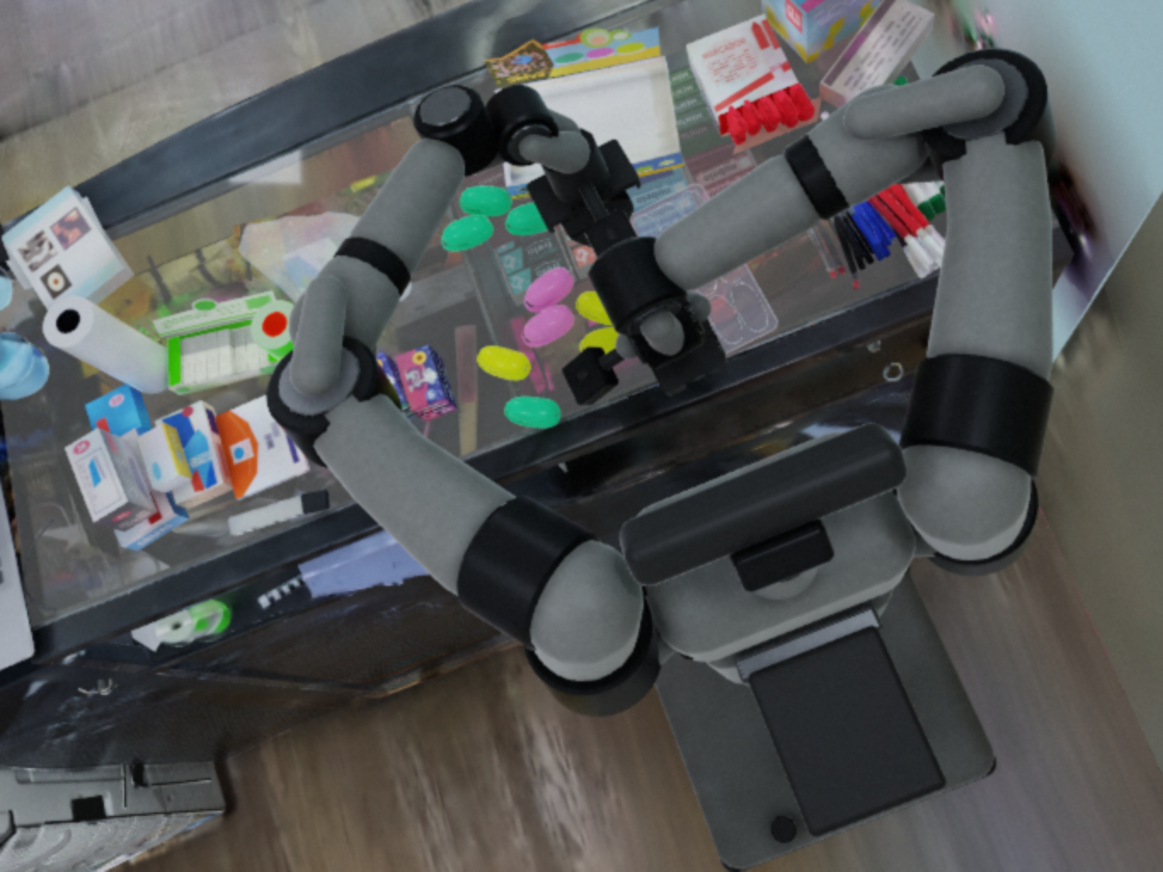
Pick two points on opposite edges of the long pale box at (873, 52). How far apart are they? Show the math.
True span ~ 6.4 cm
Opposite edges: (853, 37), (900, 73)
Apparent span = sqrt((900 - 853)**2 + (73 - 37)**2) = 59 px
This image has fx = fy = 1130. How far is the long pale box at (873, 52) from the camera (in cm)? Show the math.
Distance from the camera = focal length * true span / apparent span = 1130 * 6.4 / 59 = 122.6 cm
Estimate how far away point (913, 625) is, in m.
1.851
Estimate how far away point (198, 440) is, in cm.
121.9
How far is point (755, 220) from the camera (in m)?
0.842
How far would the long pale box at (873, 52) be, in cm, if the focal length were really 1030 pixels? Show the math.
Distance from the camera = focal length * true span / apparent span = 1030 * 6.4 / 59 = 111.7 cm
